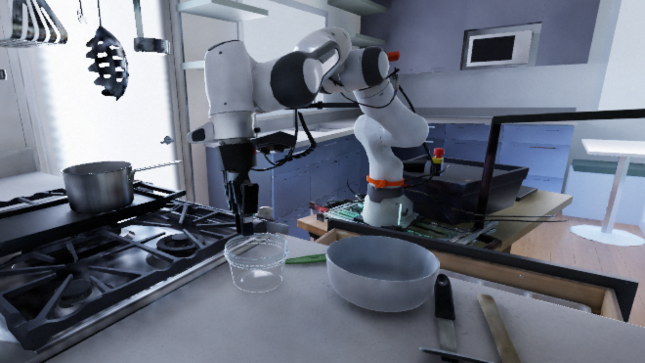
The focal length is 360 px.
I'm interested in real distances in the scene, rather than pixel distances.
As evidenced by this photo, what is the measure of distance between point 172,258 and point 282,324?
0.24 meters

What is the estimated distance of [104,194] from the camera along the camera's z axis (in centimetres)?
76.6

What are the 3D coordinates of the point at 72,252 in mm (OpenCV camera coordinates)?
(-486, 140, 614)

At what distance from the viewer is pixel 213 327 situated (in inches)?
19.97

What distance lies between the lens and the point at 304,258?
28.93 inches

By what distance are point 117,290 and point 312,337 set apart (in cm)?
30.5

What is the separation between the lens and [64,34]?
15.56 inches

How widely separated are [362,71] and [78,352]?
2.842 feet

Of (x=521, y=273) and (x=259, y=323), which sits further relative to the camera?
(x=521, y=273)

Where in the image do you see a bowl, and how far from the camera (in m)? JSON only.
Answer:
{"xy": [381, 263], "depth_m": 0.706}

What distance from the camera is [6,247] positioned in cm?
57.2

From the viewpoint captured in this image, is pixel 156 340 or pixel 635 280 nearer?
pixel 156 340

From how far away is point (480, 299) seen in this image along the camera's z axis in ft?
2.04

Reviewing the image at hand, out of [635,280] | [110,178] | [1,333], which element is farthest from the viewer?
[635,280]

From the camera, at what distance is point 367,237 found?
70.5 cm

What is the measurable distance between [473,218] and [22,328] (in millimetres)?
1387

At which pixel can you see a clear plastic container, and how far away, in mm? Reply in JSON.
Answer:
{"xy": [257, 262], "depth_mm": 580}

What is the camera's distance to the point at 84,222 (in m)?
0.70

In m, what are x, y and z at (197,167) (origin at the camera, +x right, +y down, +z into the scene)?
(-0.922, -0.095, 2.494)
